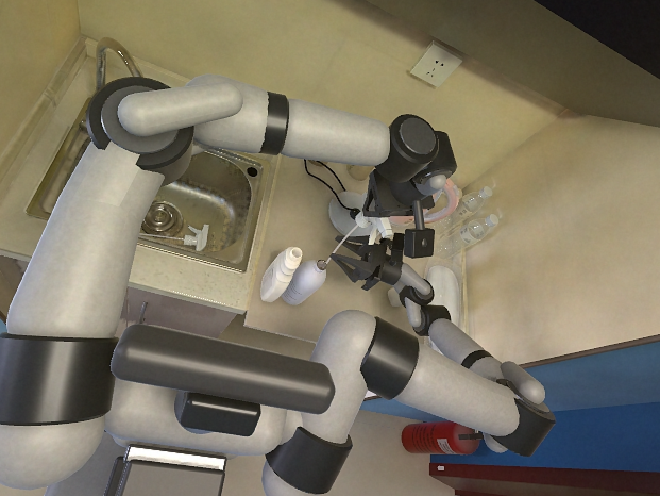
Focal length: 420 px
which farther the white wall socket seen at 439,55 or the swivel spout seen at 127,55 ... The white wall socket.
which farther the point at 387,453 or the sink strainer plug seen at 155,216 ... The point at 387,453.
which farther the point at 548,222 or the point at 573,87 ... The point at 548,222.
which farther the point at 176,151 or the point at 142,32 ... The point at 142,32.
